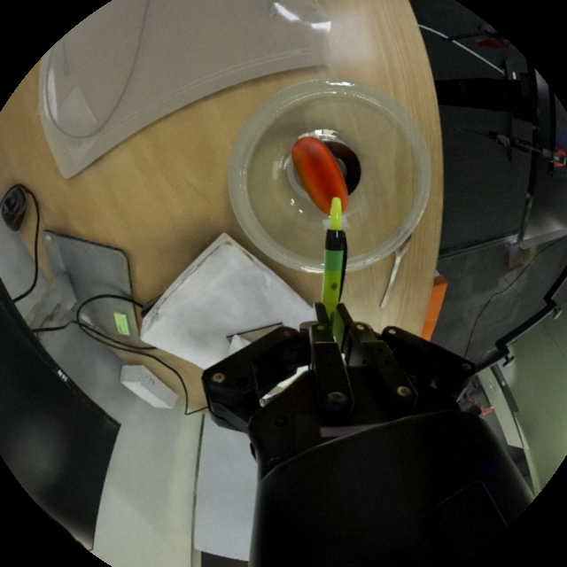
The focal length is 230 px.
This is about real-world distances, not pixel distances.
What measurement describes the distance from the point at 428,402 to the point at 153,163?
12.26 inches

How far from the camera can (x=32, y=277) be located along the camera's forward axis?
0.297 meters

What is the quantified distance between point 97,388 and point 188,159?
60.7 centimetres

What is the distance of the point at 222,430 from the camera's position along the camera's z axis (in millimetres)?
678

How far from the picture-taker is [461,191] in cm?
88.6

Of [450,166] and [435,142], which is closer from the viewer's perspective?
[435,142]

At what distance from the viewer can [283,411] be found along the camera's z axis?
0.229ft

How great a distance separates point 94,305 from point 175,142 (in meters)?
0.353

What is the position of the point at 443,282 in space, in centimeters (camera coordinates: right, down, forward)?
(46.4, -0.4, 55.0)

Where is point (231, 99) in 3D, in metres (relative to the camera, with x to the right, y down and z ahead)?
(-0.053, -0.186, 0.175)

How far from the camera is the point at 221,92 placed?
6.63 inches

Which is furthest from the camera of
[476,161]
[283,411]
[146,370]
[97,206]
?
[476,161]

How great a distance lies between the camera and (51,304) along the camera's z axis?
0.818ft

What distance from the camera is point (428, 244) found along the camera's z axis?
0.289m

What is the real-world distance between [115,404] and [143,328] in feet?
1.291

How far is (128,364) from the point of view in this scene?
0.470 meters

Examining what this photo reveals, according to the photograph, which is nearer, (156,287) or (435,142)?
(435,142)
